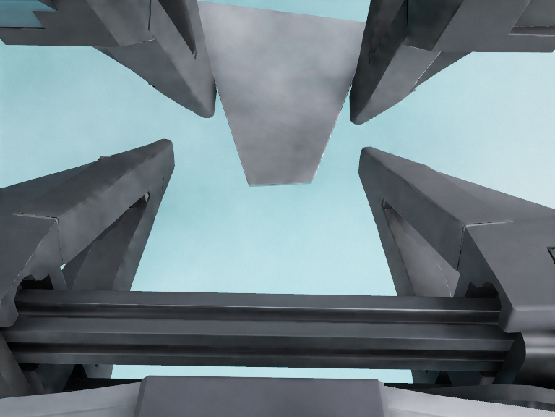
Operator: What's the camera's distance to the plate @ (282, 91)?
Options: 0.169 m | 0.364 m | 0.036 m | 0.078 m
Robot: 0.169 m
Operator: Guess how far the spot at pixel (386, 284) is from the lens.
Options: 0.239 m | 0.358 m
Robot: 0.239 m
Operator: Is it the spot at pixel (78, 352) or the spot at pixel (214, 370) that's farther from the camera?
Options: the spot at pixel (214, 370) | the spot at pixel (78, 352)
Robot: the spot at pixel (214, 370)
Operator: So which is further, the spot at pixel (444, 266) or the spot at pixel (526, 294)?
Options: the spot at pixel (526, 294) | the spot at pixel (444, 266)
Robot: the spot at pixel (444, 266)
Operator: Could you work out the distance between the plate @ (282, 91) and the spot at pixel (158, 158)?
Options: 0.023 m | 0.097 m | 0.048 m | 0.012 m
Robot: 0.048 m
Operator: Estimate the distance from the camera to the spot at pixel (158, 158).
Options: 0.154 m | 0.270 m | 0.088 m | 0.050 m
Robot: 0.154 m
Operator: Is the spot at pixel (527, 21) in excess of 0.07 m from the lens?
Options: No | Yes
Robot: Yes
